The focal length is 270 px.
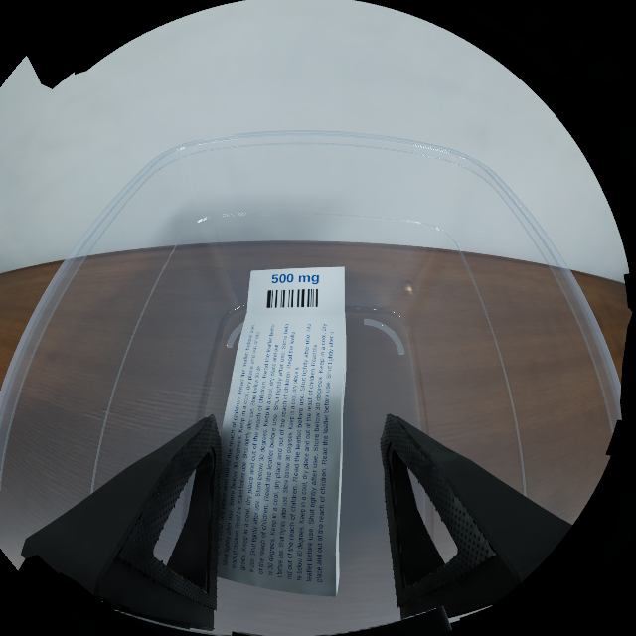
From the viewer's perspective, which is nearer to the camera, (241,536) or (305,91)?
(241,536)

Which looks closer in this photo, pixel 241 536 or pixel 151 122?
pixel 241 536

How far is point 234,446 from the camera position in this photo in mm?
94

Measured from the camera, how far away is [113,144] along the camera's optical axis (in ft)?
0.383

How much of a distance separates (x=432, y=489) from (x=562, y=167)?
0.225 meters

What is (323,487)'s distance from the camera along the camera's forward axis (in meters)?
0.083

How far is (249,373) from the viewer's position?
11.2 cm

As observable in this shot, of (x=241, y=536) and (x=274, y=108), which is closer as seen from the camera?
(x=241, y=536)

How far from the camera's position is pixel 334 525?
7.5 centimetres

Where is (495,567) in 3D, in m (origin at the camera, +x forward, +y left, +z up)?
(0.024, -0.030, -0.042)

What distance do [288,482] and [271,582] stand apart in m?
0.042

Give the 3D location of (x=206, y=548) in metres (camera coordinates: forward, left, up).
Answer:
(0.060, 0.036, -0.075)

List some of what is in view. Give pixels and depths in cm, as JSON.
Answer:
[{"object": "white medicine box", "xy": [291, 504], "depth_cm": 8.1}]

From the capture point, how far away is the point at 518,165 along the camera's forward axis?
0.420ft

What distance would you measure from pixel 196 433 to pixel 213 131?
0.511ft

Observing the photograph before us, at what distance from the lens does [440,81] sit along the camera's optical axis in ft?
0.313

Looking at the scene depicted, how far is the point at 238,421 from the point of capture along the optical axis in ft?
0.329

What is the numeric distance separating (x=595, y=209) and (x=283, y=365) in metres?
0.289
